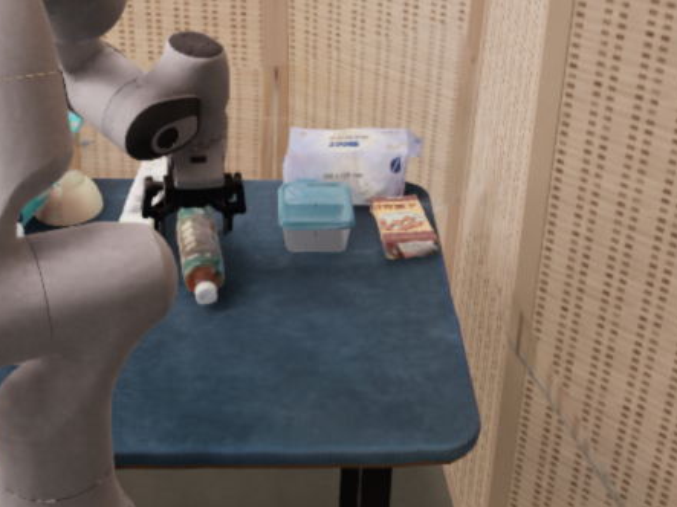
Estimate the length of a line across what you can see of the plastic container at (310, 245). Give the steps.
Physical size: about 9.3 cm
Edges: (285, 239), (346, 241)
Size in pixels = sqrt((346 - 285)^2 + (241 - 239)^2) = 61 px
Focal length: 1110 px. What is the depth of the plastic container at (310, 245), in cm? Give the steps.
Distance = focal length * physical size / size in pixels = 1110 * 9.3 / 61 = 169.2 cm
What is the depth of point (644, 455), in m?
1.66
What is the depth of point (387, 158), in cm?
181.9
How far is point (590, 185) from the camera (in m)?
1.56
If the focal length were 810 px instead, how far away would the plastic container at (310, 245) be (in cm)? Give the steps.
Distance = focal length * physical size / size in pixels = 810 * 9.3 / 61 = 123.5 cm
